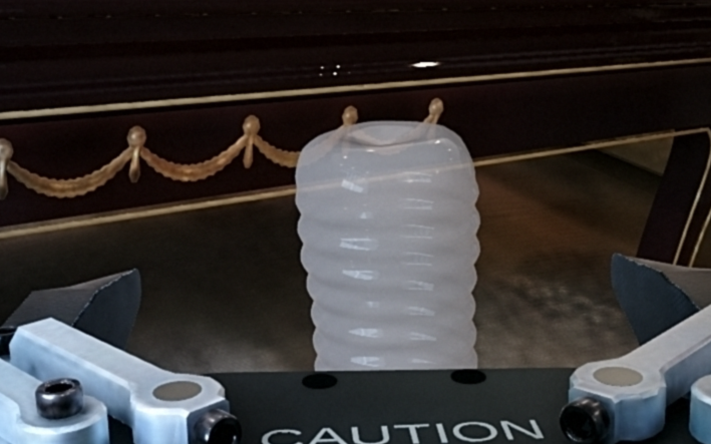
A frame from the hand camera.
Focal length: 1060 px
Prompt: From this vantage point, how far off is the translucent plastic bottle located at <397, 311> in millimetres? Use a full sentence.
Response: From the lens, the translucent plastic bottle located at <397, 311> is about 311 mm away.

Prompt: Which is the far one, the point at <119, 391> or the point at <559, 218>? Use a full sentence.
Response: Out of the point at <119, 391> and the point at <559, 218>, the one further from the camera is the point at <559, 218>.

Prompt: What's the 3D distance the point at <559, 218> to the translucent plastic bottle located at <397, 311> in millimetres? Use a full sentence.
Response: Measured point to point, the point at <559, 218> and the translucent plastic bottle located at <397, 311> are 1661 mm apart.

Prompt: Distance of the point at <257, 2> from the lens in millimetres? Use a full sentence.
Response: In this image, the depth of the point at <257, 2> is roughly 845 mm.

